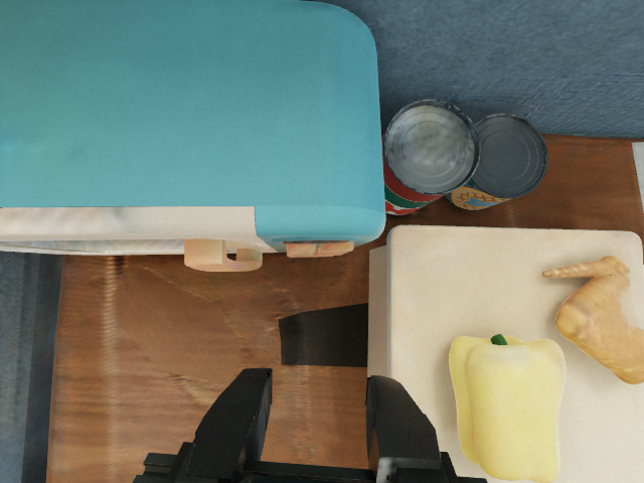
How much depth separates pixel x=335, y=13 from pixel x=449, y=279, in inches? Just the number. 1.5
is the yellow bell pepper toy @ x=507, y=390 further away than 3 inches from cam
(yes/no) yes
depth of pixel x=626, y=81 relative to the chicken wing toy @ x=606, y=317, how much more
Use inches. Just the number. 2.2
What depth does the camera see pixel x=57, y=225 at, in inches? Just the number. 4.9
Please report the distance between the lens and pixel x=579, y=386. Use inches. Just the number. 7.1
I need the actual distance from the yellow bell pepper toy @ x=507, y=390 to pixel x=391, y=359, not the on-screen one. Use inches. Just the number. 2.2
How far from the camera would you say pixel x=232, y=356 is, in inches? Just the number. 10.6
